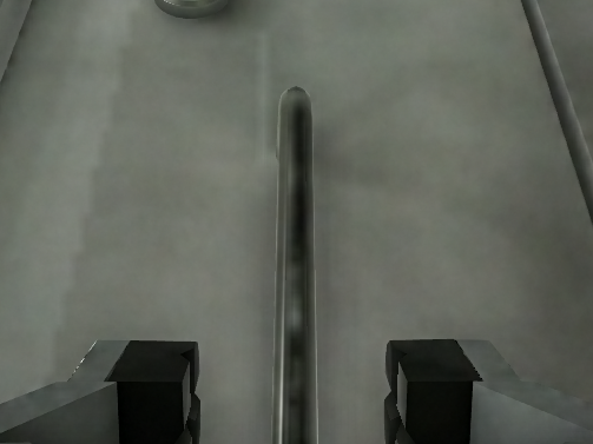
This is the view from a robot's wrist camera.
how far away is the spot at pixel [252, 110] from the spot at pixel [419, 17]
Answer in millimeters. Leave out the unit.
Answer:
69
distance the spot at pixel [369, 80] and the spot at pixel [37, 118]
Answer in millimeters. Leave out the unit.
Answer:
95
How far is the spot at pixel [252, 110] from where the picture was taken, in millimeters? Leave out the unit.
Answer:
197
How far is the spot at pixel [37, 118] from me, looking through this camera, in millimeters? Leave out the unit.
Answer:
190
Can you tell how far the spot at pixel [432, 211] is from the camera, in millimeters? Leave out the unit.
Answer:
179
